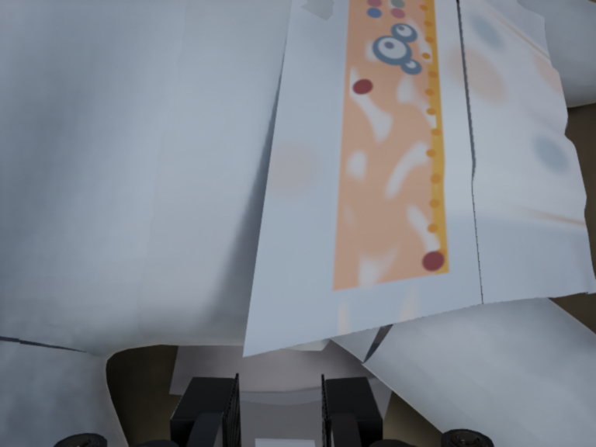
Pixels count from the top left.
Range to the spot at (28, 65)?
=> 184 mm
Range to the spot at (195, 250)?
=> 169 mm
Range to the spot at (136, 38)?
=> 187 mm
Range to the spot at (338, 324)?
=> 130 mm
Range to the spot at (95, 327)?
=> 178 mm
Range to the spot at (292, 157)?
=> 153 mm
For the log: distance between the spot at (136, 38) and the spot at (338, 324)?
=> 122 mm
